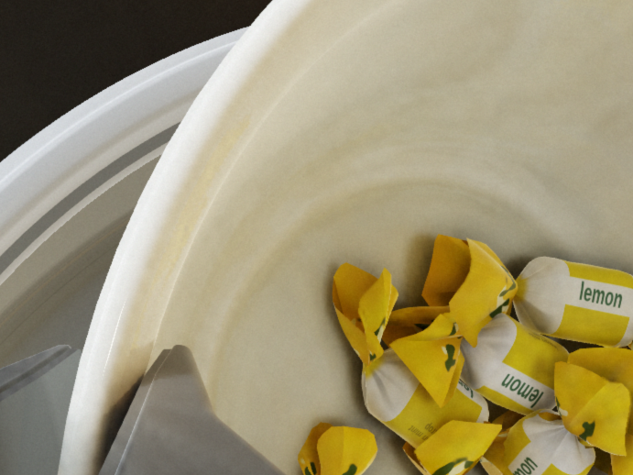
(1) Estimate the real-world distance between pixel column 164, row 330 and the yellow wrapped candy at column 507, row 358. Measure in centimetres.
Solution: 6.4 centimetres
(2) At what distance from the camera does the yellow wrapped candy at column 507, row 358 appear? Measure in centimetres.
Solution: 17.0 centimetres
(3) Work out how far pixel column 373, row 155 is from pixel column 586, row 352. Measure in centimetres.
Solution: 5.2 centimetres
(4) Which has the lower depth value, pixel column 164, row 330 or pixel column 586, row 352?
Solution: Pixel column 164, row 330
